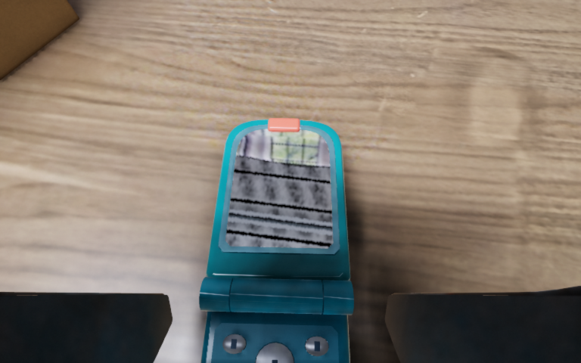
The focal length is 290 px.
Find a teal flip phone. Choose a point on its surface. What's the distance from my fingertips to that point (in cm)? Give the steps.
Where the fingertips would meet: at (278, 306), depth ≈ 10.1 cm
Teal flip phone: at (299, 224), depth ≈ 10.9 cm
Forward = object depth - fingertip depth = 10.9 - 10.1 = 0.8 cm
Right of the fingertips ≈ 0.7 cm
Down from the fingertips ≈ -2.7 cm
Total distance = sqrt(forward^2 + right^2 + down^2) = sqrt(0.8^2 + 0.7^2 + (-2.7)^2) = 2.9 cm
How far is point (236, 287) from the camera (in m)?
0.097
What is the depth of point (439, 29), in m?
0.187
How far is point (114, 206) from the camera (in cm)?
13.8
